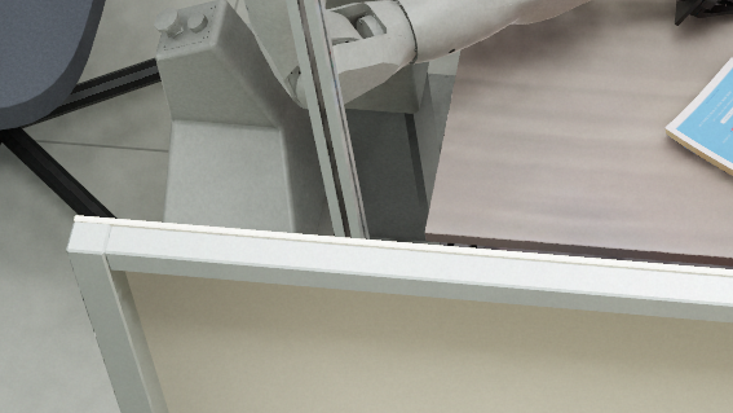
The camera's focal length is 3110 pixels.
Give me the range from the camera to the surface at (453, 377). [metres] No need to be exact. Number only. 2.9
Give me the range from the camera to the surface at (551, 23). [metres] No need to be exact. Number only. 4.2
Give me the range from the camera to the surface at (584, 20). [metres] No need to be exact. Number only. 4.2
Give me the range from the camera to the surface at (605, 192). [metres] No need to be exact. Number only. 4.0
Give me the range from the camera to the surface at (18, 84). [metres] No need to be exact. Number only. 4.6
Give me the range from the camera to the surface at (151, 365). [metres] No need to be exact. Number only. 3.0
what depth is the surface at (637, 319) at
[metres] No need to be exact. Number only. 2.8
